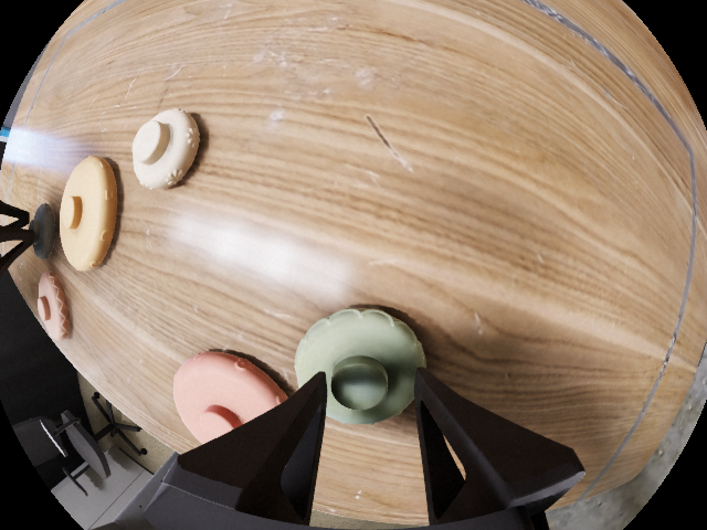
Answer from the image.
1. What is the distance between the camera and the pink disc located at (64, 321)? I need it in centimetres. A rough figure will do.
14 centimetres
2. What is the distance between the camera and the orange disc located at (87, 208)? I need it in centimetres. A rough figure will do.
12 centimetres
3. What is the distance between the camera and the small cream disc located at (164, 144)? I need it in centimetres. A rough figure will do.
11 centimetres
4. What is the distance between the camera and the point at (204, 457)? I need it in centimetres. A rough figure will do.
4 centimetres
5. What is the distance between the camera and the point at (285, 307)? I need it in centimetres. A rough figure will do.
13 centimetres
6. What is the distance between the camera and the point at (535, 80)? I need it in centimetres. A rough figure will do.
11 centimetres
